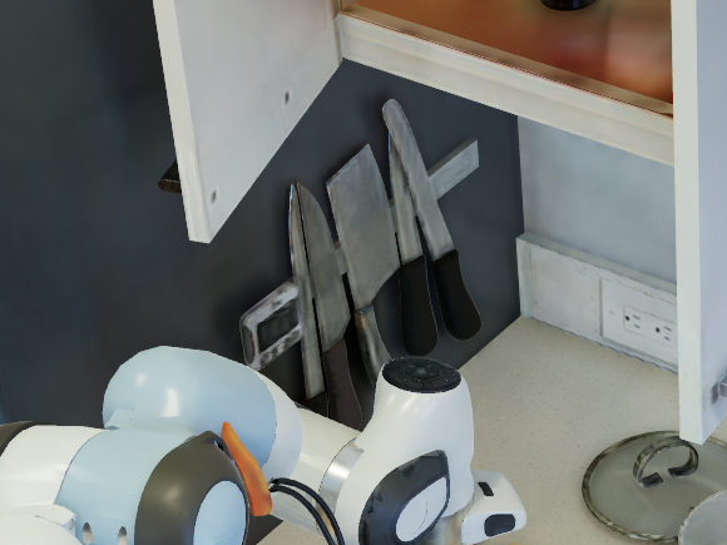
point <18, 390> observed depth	2.23 metres
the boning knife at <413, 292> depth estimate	2.66 metres
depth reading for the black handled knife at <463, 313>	2.75 metres
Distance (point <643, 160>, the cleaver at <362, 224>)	0.32 metres
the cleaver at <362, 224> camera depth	2.56 metres
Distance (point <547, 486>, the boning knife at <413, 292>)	0.24 metres
